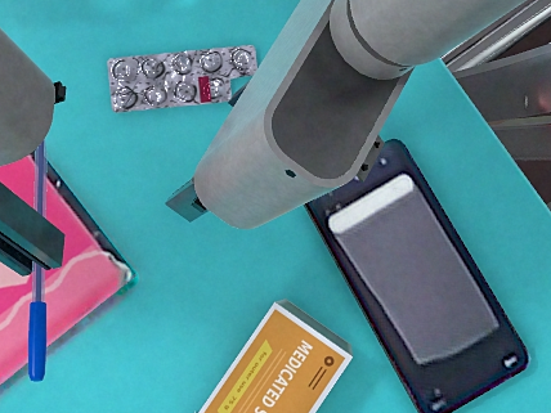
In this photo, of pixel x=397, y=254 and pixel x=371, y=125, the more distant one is pixel x=397, y=254.
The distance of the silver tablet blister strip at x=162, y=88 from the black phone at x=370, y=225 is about 16.0cm.
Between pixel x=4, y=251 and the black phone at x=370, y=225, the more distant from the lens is the black phone at x=370, y=225.
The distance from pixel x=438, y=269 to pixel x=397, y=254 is 2.8cm.
